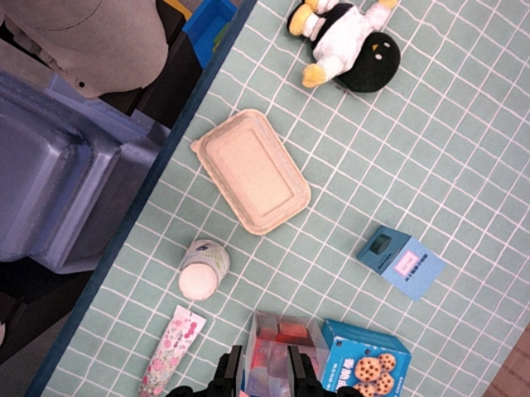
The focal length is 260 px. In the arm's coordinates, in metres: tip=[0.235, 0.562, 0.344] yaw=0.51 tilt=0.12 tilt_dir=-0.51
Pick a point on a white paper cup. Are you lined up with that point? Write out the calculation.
White paper cup: pixel (195, 282)
Going straight down, the gripper lands at: (254, 251)
Offset right in the picture ≈ -0.082 m
Offset up in the picture ≈ -0.018 m
Picture right, in the arm's axes = (cos(yaw), sin(yaw)) = (cos(0.51), sin(0.51)) = (0.873, 0.488)
Picture up, in the arm's axes = (-sin(yaw), cos(yaw)) = (-0.488, 0.873)
Move = offset right × picture right + offset up × picture up = -0.082 × (0.873, 0.488) + (-0.018) × (-0.488, 0.873) = (-0.063, -0.056) m
New position = tip + move = (0.235, 0.562) + (-0.063, -0.056) = (0.172, 0.506) m
Length of the move = √((-0.063)² + (-0.056)²) = 0.084 m
Lined up (within 0.02 m)? 0.084 ≥ 0.02, so no
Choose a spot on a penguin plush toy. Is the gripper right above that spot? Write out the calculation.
Penguin plush toy: pixel (346, 50)
Going straight down, the gripper lands at: (254, 251)
Offset right in the picture ≈ 0.130 m
Offset up in the picture ≈ 0.300 m
Picture right, in the arm's axes = (cos(yaw), sin(yaw)) = (cos(0.51), sin(0.51)) = (0.873, 0.488)
Picture up, in the arm's axes = (-sin(yaw), cos(yaw)) = (-0.488, 0.873)
Move = offset right × picture right + offset up × picture up = 0.130 × (0.873, 0.488) + 0.300 × (-0.488, 0.873) = (-0.033, 0.325) m
New position = tip + move = (0.235, 0.562) + (-0.033, 0.325) = (0.202, 0.887) m
Length of the move = √((-0.033)² + 0.325²) = 0.327 m
Lined up (within 0.02 m)? 0.327 ≥ 0.02, so no
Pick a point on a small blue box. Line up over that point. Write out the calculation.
Small blue box: pixel (388, 245)
Going straight down, the gripper lands at: (254, 251)
Offset right in the picture ≈ 0.199 m
Offset up in the picture ≈ 0.020 m
Picture right, in the arm's axes = (cos(yaw), sin(yaw)) = (cos(0.51), sin(0.51)) = (0.873, 0.488)
Picture up, in the arm's axes = (-sin(yaw), cos(yaw)) = (-0.488, 0.873)
Move = offset right × picture right + offset up × picture up = 0.199 × (0.873, 0.488) + 0.020 × (-0.488, 0.873) = (0.164, 0.115) m
New position = tip + move = (0.235, 0.562) + (0.164, 0.115) = (0.399, 0.677) m
Length of the move = √(0.164² + 0.115²) = 0.200 m
Already lined up (within 0.02 m)? 0.200 ≥ 0.02, so no
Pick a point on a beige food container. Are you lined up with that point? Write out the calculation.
Beige food container: pixel (266, 168)
Going straight down, the gripper lands at: (254, 251)
Offset right in the picture ≈ 0.015 m
Offset up in the picture ≈ 0.136 m
Picture right, in the arm's axes = (cos(yaw), sin(yaw)) = (cos(0.51), sin(0.51)) = (0.873, 0.488)
Picture up, in the arm's axes = (-sin(yaw), cos(yaw)) = (-0.488, 0.873)
Move = offset right × picture right + offset up × picture up = 0.015 × (0.873, 0.488) + 0.136 × (-0.488, 0.873) = (-0.053, 0.126) m
New position = tip + move = (0.235, 0.562) + (-0.053, 0.126) = (0.182, 0.688) m
Length of the move = √((-0.053)² + 0.126²) = 0.137 m
Lined up (within 0.02 m)? 0.137 ≥ 0.02, so no
